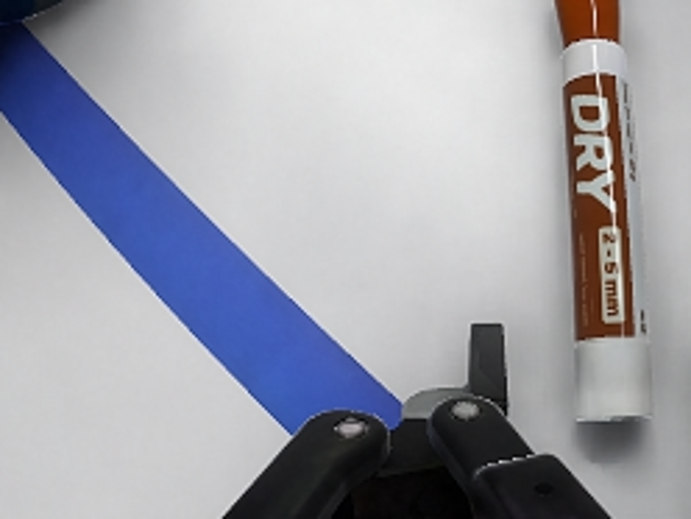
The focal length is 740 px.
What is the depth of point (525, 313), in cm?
17.8
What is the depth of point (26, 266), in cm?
18.6
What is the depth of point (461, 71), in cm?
19.6
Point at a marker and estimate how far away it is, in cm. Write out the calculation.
Location: (600, 316)
Edges: (568, 231), (643, 228)
Apparent span = √((643 - 568)² + (231 - 228)²) = 75 px
True span ≈ 1.7 cm
Distance = focal length × true span / apparent span = 740 × 1.7 / 75 = 16.8 cm
